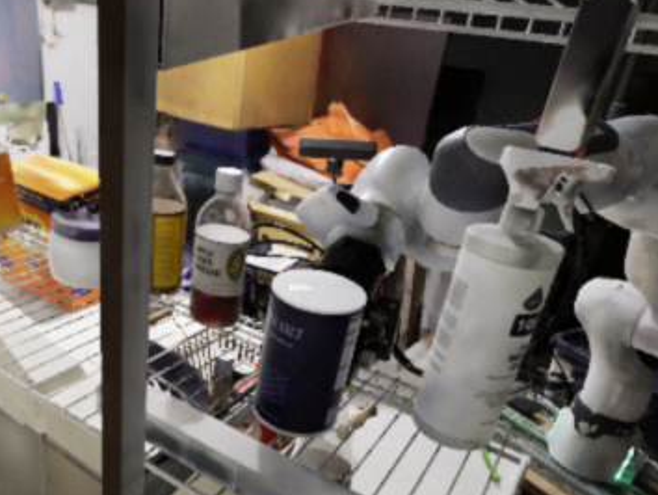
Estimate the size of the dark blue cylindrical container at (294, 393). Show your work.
Real size ≈ 15.8 cm
Edge pixels: (283, 435), (324, 272)
Size in pixels = √((324 - 283)² + (435 - 272)²) = 168 px
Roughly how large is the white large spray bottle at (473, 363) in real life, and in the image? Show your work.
Real size ≈ 20.7 cm
Edge pixels: (446, 446), (516, 236)
Size in pixels = √((516 - 446)² + (446 - 236)²) = 221 px
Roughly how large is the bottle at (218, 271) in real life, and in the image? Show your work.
Real size ≈ 16.7 cm
Edge pixels: (214, 329), (226, 191)
Size in pixels = √((226 - 214)² + (329 - 191)²) = 139 px
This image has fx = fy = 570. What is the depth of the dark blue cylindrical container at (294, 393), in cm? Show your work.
Depth = focal length · real size / size in pixels = 570 · 15.8 / 168 = 53.6 cm
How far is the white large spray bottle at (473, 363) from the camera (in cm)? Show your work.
Depth = focal length · real size / size in pixels = 570 · 20.7 / 221 = 53.4 cm
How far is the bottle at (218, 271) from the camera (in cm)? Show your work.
Depth = focal length · real size / size in pixels = 570 · 16.7 / 139 = 68.5 cm
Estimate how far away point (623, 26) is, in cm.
34.1
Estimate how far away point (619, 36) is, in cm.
34.3
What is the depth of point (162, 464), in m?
0.50
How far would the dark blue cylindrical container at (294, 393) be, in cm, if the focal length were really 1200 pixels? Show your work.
Depth = focal length · real size / size in pixels = 1200 · 15.8 / 168 = 112.9 cm
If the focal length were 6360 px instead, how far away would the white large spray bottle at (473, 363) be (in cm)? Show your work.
Depth = focal length · real size / size in pixels = 6360 · 20.7 / 221 = 595.7 cm
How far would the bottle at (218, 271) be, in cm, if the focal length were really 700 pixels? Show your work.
Depth = focal length · real size / size in pixels = 700 · 16.7 / 139 = 84.1 cm
